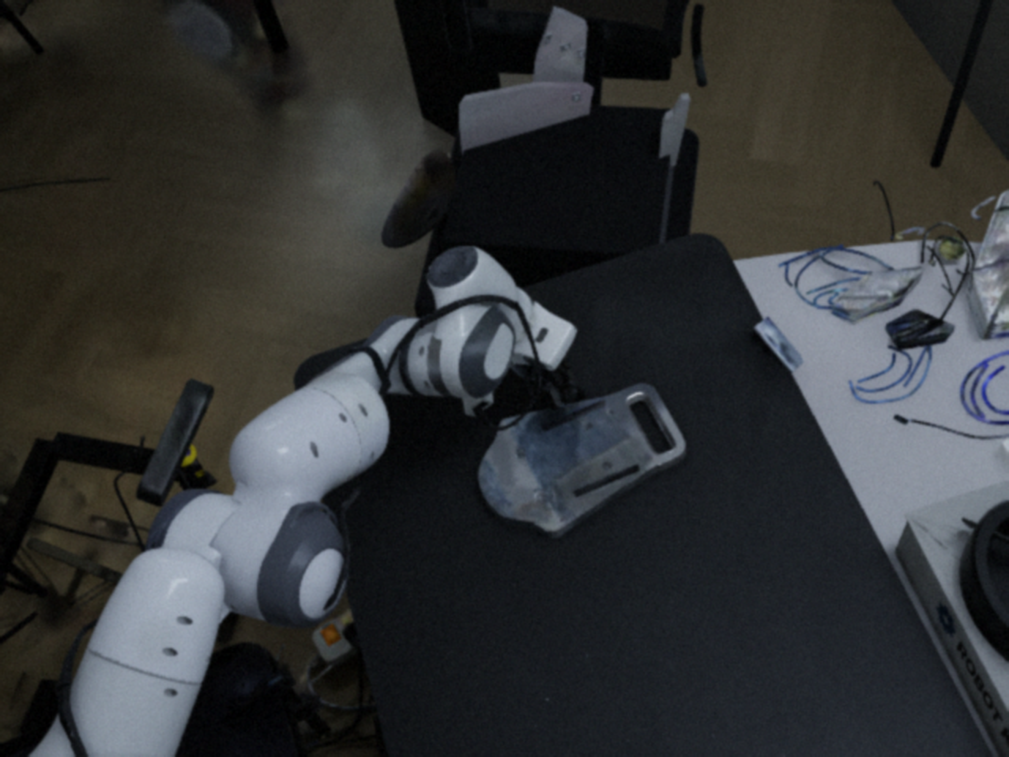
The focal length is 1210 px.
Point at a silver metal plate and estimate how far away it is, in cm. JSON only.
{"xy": [546, 469], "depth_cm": 166.2}
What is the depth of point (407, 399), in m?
1.77
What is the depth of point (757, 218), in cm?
277.9
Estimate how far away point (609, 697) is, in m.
1.51
